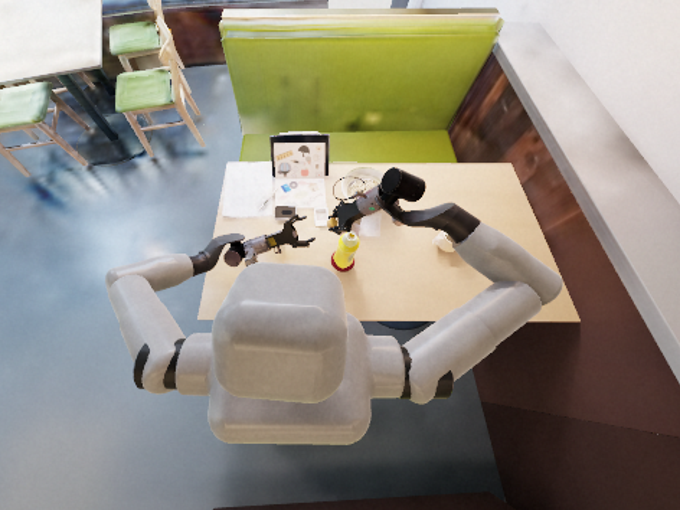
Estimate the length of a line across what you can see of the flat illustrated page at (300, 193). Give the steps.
True size ~ 21.6 cm
Opposite edges: (275, 193), (325, 193)
Apparent size = 325 - 275 = 50 px
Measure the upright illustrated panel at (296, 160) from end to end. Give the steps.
True size ~ 21.2 cm
Opposite edges: (275, 160), (324, 160)
Apparent size = 324 - 275 = 49 px
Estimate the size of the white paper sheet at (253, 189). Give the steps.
True size ~ 20.7 cm
Opposite edges: (224, 189), (272, 189)
Apparent size = 272 - 224 = 48 px
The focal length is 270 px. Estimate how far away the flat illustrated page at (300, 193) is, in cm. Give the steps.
Distance from the camera = focal length * true size / apparent size = 270 * 21.6 / 50 = 116.6 cm
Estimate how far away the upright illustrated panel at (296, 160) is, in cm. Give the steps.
Distance from the camera = focal length * true size / apparent size = 270 * 21.2 / 49 = 116.8 cm
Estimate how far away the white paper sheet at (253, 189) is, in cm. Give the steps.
Distance from the camera = focal length * true size / apparent size = 270 * 20.7 / 48 = 116.4 cm
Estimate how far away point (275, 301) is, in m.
0.287
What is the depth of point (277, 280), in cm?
32.5
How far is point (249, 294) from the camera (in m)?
0.296
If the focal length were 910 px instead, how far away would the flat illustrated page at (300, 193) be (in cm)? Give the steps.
Distance from the camera = focal length * true size / apparent size = 910 * 21.6 / 50 = 393.1 cm
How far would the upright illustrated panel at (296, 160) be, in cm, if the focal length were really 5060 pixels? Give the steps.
Distance from the camera = focal length * true size / apparent size = 5060 * 21.2 / 49 = 2189.2 cm
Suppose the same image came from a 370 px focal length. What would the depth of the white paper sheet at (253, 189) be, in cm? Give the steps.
Distance from the camera = focal length * true size / apparent size = 370 * 20.7 / 48 = 159.6 cm
